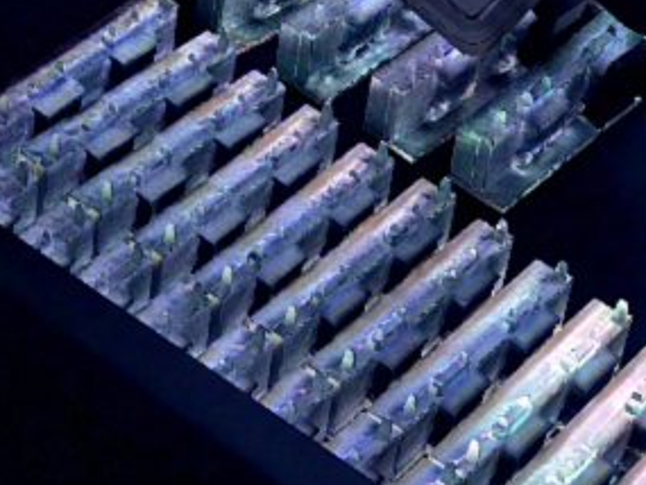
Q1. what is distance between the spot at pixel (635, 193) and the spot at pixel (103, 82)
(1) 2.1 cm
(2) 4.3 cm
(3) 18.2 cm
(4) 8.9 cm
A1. (3) 18.2 cm

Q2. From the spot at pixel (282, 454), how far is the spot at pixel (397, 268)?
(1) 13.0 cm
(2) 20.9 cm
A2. (2) 20.9 cm

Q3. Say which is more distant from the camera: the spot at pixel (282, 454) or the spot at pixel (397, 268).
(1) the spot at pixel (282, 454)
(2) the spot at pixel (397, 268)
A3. (2) the spot at pixel (397, 268)

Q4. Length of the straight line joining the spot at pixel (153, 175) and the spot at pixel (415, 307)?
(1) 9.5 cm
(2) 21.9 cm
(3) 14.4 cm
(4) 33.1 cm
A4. (1) 9.5 cm

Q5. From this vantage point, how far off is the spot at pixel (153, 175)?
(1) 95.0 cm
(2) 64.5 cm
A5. (1) 95.0 cm

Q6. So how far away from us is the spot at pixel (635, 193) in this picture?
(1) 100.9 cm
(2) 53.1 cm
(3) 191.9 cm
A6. (1) 100.9 cm

